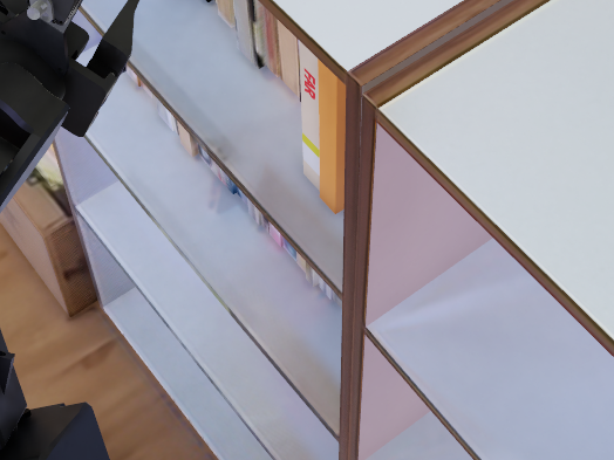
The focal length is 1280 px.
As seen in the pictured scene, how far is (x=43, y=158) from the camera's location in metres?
1.90

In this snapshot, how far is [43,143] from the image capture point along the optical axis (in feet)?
2.44

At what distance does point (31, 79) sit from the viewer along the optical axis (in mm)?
748

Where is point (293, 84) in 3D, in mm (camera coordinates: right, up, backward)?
(-12, 133, -1167)

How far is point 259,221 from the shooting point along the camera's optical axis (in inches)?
56.70

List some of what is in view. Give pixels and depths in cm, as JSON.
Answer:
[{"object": "shelf book", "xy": [290, 47], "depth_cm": 112.6}]

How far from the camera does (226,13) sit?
1208mm

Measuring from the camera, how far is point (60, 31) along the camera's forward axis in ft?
2.41

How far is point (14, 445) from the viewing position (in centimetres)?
76.8

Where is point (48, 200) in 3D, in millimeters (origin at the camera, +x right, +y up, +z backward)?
(-384, 44, -1899)

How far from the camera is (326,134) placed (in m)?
1.02

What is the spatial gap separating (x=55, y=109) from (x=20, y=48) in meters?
0.04
